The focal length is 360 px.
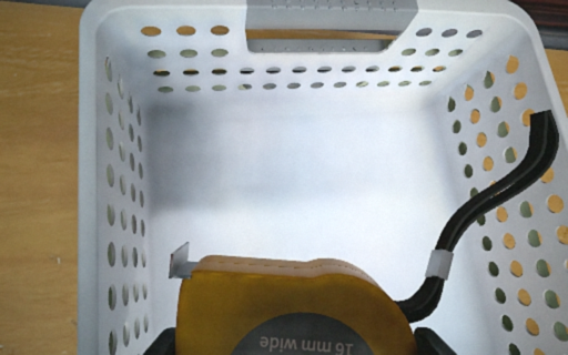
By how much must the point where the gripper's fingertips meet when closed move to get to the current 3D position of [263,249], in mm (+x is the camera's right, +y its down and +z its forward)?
(-15, -5, 109)

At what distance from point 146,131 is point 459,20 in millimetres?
175

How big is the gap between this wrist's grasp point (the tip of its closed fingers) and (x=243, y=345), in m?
0.019

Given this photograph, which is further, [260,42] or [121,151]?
[260,42]

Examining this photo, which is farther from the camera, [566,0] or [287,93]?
[566,0]

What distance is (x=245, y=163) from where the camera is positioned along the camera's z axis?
0.712 feet

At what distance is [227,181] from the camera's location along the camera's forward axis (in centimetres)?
21.2

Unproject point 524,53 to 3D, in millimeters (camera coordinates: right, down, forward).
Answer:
(120, -62, 179)

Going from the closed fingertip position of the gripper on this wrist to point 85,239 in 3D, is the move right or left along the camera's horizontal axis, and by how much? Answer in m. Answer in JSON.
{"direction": "left", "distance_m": 0.067}

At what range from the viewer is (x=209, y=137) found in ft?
0.712

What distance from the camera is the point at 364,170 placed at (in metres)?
0.231

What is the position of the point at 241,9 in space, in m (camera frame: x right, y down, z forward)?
(-0.018, -0.070, 0.149)

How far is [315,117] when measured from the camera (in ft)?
0.767

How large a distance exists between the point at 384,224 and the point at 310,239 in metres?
0.049

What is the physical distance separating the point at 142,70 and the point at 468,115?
7.34 inches

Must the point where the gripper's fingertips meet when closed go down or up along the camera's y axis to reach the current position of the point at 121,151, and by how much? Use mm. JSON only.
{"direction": "up", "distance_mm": 58}

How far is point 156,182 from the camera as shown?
20.3 cm

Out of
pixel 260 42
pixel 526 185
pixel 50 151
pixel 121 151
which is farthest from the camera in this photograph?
pixel 50 151

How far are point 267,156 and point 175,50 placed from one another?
0.269 ft

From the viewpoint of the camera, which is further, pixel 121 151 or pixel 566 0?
pixel 566 0

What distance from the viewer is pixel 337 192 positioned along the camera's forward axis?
0.223 metres

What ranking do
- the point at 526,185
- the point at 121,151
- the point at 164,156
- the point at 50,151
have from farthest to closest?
the point at 50,151 > the point at 164,156 > the point at 121,151 > the point at 526,185

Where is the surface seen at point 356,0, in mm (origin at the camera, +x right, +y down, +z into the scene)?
(32, -79, 159)

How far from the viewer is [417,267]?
22.0cm

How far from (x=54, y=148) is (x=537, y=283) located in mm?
315

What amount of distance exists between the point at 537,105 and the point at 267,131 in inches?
5.64

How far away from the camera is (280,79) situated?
20.4 centimetres
